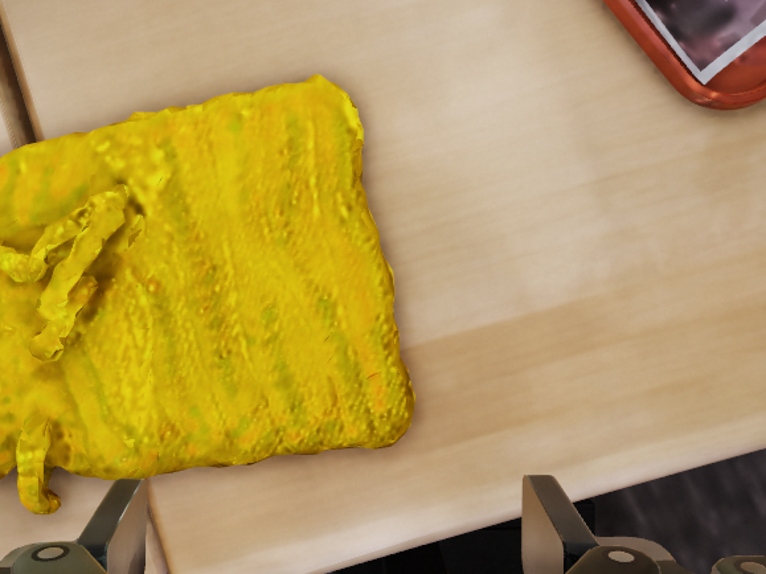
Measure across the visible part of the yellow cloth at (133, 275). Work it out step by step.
Physical size ≈ 16.5 cm
Opposite edges: (104, 125), (173, 472)
Apparent size = sqrt((173 - 104)^2 + (472 - 125)^2) = 354 px
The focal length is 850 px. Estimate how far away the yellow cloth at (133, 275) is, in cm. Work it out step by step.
Distance from the camera = focal length * physical size / apparent size = 850 * 16.5 / 354 = 39.6 cm
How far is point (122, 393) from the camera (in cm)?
39.3
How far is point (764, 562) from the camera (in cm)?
12.9
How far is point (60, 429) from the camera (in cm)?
40.0
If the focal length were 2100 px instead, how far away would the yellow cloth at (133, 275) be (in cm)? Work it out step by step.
Distance from the camera = focal length * physical size / apparent size = 2100 * 16.5 / 354 = 97.9 cm
